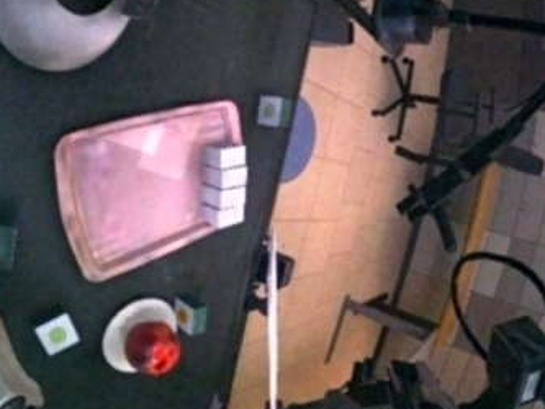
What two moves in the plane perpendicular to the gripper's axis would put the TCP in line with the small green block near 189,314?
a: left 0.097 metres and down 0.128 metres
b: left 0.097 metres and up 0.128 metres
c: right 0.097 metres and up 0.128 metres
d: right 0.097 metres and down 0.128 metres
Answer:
a
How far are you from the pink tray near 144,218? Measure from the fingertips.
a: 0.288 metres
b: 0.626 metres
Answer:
a
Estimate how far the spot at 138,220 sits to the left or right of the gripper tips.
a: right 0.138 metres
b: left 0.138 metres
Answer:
b
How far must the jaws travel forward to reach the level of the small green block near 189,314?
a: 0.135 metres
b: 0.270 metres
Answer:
b
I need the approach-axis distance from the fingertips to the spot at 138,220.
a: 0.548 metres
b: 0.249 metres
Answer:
b
